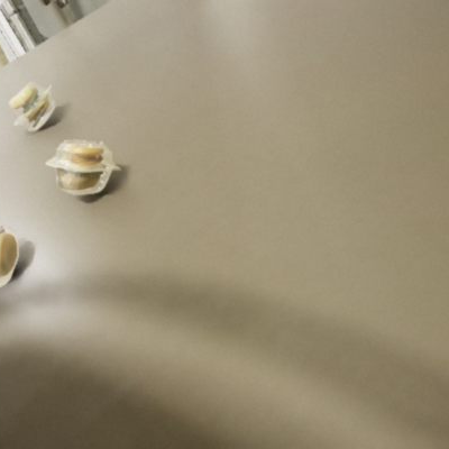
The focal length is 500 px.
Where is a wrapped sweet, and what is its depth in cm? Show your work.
Position in the image: (30, 110)
Opposite edges: (27, 84), (38, 128)
Span in pixels = sqrt((38 - 27)^2 + (128 - 84)^2) = 45 px
Actual span ≈ 3.7 cm
Depth = focal length * actual span / span in pixels = 500 * 3.7 / 45 = 41.1 cm
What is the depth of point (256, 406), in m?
0.18
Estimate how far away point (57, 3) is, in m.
1.03
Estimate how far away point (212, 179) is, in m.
0.29
